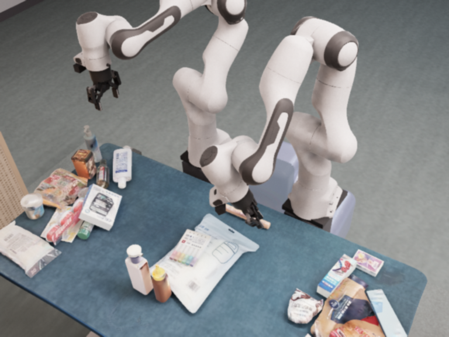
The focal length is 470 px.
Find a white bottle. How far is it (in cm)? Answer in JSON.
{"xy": [122, 166], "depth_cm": 194.3}
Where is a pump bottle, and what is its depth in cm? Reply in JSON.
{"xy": [134, 264], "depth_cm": 144.1}
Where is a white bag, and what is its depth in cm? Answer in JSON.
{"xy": [208, 274], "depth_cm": 155.0}
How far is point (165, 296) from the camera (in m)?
1.498
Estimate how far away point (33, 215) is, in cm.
177.1
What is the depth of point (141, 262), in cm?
144.3
